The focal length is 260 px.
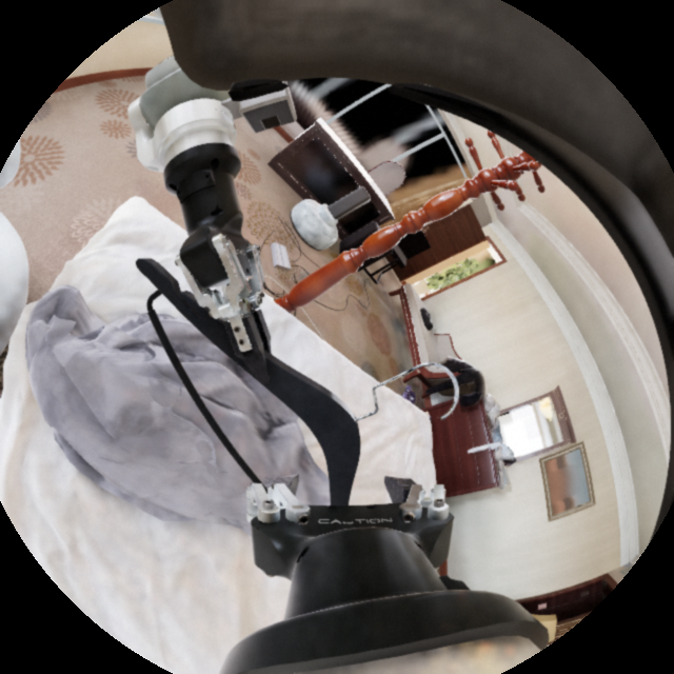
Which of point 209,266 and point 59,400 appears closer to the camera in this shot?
point 209,266

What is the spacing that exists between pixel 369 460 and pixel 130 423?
0.778 meters

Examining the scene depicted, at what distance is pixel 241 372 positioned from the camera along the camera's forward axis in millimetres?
523

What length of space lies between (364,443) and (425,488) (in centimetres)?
62.6

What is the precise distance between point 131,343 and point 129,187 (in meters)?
1.380

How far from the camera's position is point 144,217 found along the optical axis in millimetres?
451

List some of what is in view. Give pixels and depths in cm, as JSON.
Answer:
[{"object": "black clothes hanger", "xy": [337, 417], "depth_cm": 21.5}, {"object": "reddish-brown wooden clothes stand", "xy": [501, 175], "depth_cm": 54.5}]

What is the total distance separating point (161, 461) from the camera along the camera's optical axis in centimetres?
27.8

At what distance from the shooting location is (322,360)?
85.0 cm

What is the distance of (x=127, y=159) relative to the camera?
3.122 ft

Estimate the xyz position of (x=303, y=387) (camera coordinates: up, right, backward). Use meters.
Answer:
(-0.041, -0.027, -0.207)

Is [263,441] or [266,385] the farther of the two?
[263,441]

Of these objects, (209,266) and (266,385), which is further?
(266,385)

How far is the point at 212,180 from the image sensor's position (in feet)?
0.496

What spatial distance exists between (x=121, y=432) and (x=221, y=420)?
0.544ft

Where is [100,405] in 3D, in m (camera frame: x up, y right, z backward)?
(-0.092, -0.315, -0.232)

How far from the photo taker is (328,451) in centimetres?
22.4

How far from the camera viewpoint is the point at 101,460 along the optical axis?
0.707ft
